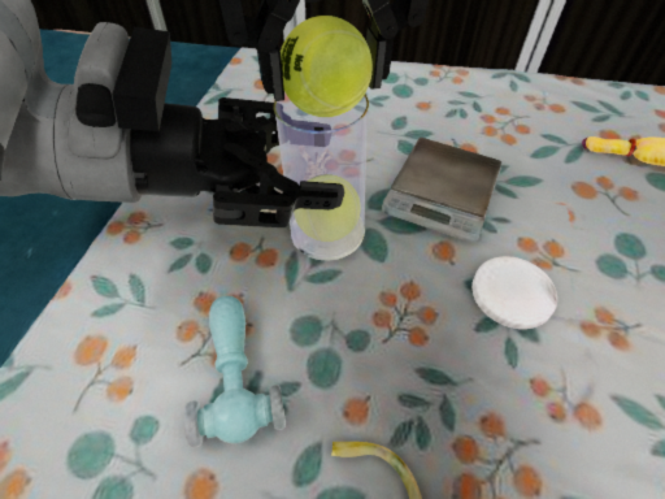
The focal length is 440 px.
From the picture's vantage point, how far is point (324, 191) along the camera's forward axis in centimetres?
35.8

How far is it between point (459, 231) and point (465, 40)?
0.719 m

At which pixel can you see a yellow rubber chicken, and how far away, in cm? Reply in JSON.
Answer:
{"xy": [650, 153], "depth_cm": 51.4}

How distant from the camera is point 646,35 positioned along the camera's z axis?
33.57 inches

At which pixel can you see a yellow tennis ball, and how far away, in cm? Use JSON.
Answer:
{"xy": [334, 85], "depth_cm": 29.0}

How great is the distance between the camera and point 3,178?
1.020ft

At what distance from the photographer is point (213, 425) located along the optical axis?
0.316 m

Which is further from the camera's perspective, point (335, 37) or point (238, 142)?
point (238, 142)

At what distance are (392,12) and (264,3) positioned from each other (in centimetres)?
8.5

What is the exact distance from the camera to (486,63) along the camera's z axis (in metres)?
1.021

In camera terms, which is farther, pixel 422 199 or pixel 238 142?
pixel 422 199

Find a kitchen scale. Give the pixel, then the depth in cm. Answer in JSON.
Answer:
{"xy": [425, 191], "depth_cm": 47.9}

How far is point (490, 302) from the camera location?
0.404 meters

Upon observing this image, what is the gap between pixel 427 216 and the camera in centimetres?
46.3

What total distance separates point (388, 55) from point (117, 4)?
1.060m

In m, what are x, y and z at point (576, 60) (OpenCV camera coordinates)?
(0.529, -0.411, 0.950)

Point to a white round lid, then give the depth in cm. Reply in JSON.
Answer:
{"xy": [534, 291], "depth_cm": 41.1}

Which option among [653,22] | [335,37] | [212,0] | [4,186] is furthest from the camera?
[212,0]

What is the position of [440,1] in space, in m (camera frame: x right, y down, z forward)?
(0.231, -0.526, 0.930)

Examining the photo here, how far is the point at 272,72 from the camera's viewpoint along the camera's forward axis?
0.975 feet

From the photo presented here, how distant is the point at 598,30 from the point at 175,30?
104.8 cm
